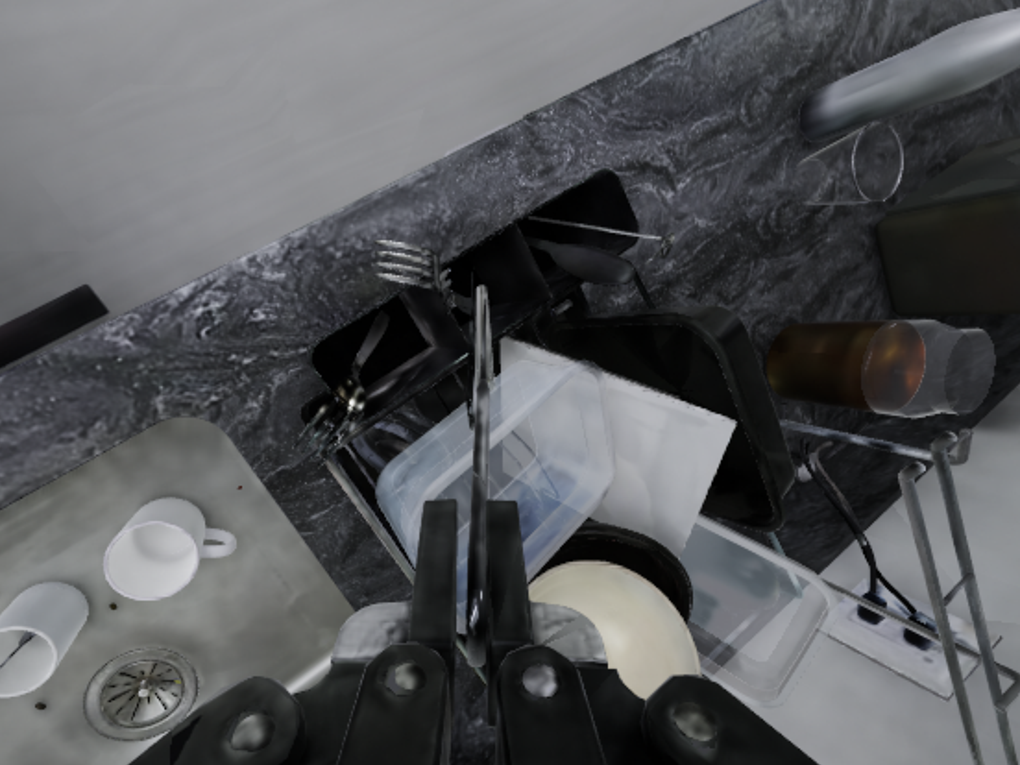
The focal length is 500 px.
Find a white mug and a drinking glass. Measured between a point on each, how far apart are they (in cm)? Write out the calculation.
White mug: at (152, 538), depth ~ 55.1 cm
Drinking glass: at (839, 170), depth ~ 57.9 cm
Offset in the image plane ~ 88.1 cm
Depth offset = 57.9 - 55.1 = 2.8 cm
Total distance = sqrt(offset in the image plane**2 + depth offset**2) = sqrt(88.1**2 + 2.8**2) = 88.1 cm
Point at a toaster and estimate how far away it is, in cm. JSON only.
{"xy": [972, 231], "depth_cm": 61.2}
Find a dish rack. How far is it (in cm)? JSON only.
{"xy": [956, 520], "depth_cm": 25.0}
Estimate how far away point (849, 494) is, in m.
0.674
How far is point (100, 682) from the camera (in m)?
0.566
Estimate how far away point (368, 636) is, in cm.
7.9
